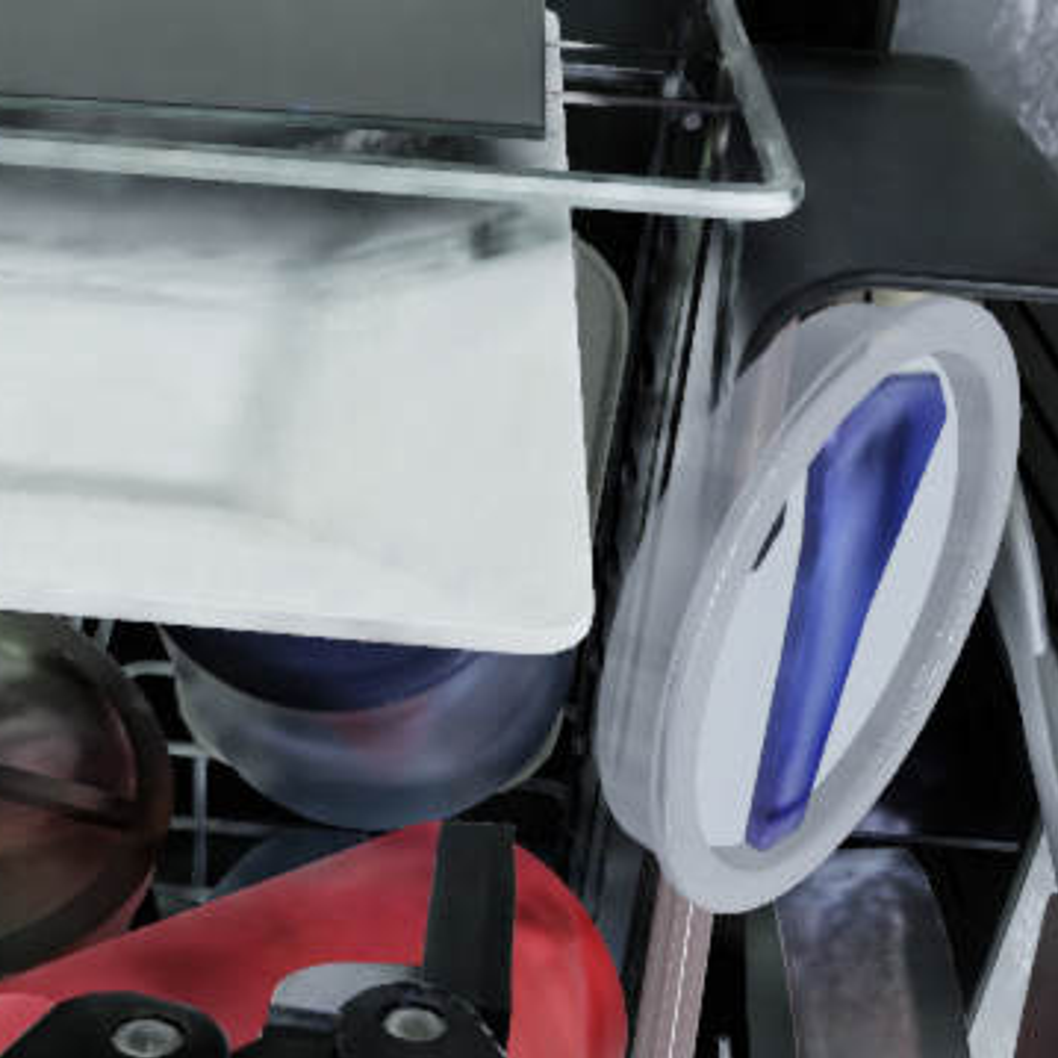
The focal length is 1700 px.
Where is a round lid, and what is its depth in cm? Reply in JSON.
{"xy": [832, 579], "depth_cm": 23.0}
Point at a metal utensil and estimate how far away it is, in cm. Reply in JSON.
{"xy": [1024, 593], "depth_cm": 26.3}
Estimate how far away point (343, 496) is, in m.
0.178
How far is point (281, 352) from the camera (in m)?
0.210
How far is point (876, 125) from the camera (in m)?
0.272
